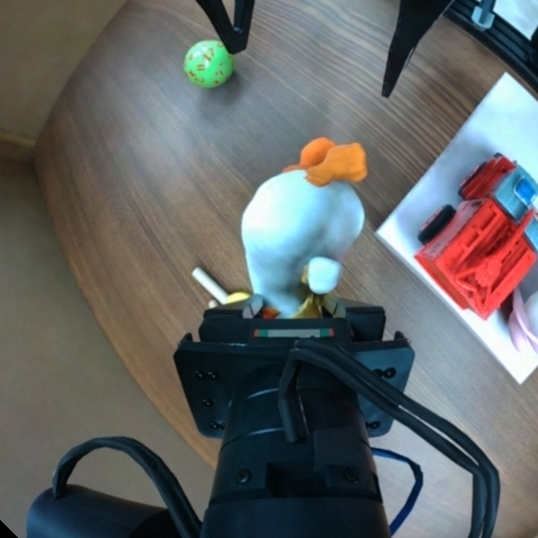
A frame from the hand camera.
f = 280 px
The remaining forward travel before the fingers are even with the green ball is 142 mm.
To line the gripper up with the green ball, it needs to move 88 mm to the left.
